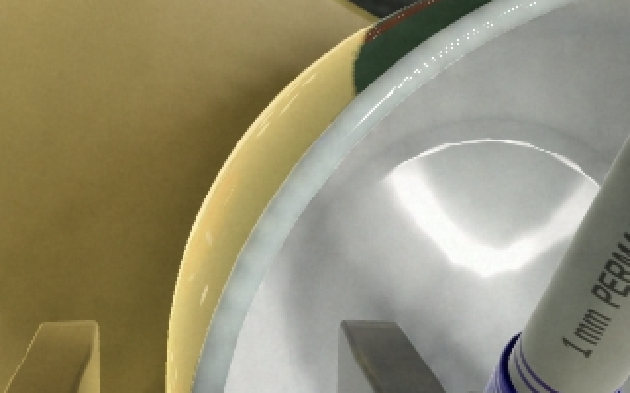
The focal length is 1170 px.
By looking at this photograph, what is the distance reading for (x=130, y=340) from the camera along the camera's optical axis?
212 millimetres

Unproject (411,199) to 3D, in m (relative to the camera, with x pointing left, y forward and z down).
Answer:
(-0.017, 0.210, 0.001)

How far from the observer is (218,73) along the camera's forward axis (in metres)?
0.21

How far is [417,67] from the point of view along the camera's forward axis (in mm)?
123

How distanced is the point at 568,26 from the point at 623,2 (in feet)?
0.06

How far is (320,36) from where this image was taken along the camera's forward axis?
211 mm

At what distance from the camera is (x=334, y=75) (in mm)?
142

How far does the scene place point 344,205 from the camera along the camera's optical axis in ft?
0.68

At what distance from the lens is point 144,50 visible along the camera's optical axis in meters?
0.21

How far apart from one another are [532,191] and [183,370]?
0.326 ft

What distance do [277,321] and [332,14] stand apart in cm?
5.5

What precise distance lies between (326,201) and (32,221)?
0.05 metres

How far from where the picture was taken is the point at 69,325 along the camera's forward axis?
0.455ft

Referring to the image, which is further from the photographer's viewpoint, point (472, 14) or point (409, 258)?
point (409, 258)

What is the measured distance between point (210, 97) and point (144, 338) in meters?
0.05

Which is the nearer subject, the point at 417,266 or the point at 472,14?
the point at 472,14

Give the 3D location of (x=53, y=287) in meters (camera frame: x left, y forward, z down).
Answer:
(0.047, 0.208, 0.017)

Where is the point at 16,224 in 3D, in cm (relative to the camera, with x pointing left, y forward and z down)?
(5.3, 20.6, 0.5)

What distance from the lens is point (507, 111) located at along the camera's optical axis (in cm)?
20.8

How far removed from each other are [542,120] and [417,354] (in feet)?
0.29
